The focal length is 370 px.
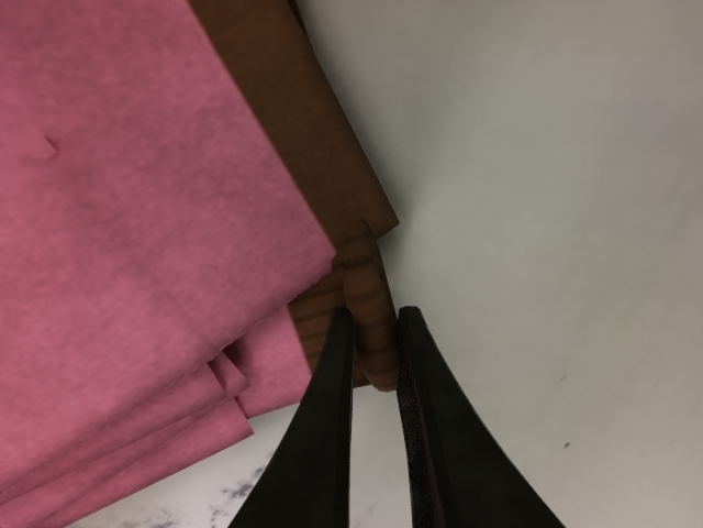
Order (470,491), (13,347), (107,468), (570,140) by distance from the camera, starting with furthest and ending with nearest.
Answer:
1. (570,140)
2. (107,468)
3. (13,347)
4. (470,491)

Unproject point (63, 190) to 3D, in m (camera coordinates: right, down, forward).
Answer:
(-0.067, -0.017, 0.086)

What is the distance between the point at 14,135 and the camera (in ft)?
0.263

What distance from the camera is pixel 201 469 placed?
6.00 inches

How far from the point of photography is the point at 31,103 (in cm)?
8.1

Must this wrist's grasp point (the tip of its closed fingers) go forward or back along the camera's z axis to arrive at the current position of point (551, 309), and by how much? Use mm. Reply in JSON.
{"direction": "forward", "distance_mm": 56}

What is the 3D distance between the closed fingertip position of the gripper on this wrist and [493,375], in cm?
9.2

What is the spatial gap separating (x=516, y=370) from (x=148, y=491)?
16.9 cm

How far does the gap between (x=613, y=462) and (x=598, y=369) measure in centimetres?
7.5

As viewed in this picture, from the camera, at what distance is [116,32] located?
0.084 meters

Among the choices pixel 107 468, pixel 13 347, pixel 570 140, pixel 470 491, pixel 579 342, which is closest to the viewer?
pixel 470 491

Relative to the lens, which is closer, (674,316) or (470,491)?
(470,491)

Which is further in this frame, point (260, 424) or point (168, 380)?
point (260, 424)

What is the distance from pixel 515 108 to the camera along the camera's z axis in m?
0.137

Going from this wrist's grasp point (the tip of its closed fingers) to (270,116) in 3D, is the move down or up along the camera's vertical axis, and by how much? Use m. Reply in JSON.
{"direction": "up", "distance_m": 0.059}

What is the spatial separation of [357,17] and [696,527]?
396 mm

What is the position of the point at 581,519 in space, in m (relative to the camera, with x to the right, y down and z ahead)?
(0.143, 0.159, 0.229)

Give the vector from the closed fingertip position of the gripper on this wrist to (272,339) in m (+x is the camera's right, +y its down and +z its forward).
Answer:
(-0.034, 0.006, 0.010)

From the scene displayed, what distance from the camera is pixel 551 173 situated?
0.149 m

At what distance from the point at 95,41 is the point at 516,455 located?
9.43 inches

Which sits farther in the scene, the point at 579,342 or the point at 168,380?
the point at 579,342

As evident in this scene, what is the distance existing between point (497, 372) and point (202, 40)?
0.172 metres

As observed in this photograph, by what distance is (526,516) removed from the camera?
0.202ft

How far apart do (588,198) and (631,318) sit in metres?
0.074

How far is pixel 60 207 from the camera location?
8.6cm

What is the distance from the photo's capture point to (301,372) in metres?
0.129

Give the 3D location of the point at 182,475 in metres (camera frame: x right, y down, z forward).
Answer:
(-0.069, 0.087, 0.151)
